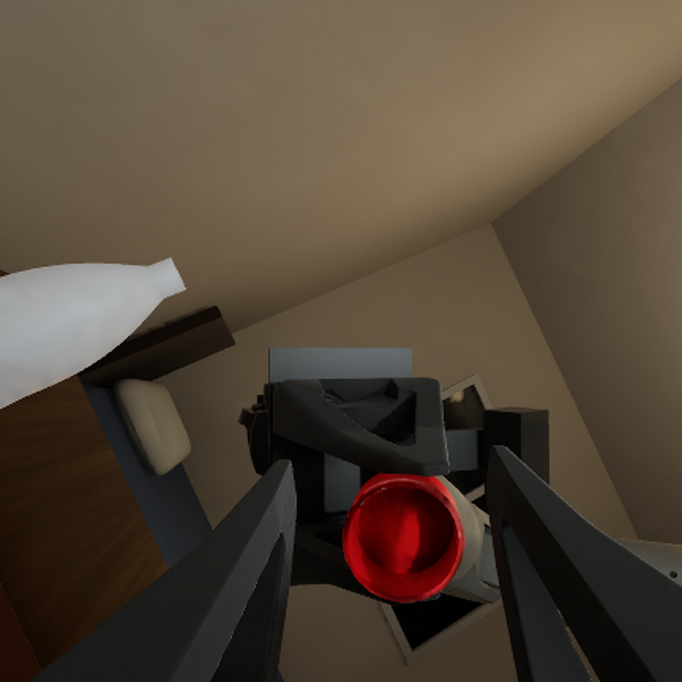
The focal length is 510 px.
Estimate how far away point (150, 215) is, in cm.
87.8
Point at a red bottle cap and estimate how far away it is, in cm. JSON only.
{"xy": [409, 518], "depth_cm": 14.3}
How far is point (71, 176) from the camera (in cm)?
66.1
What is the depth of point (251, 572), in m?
0.080
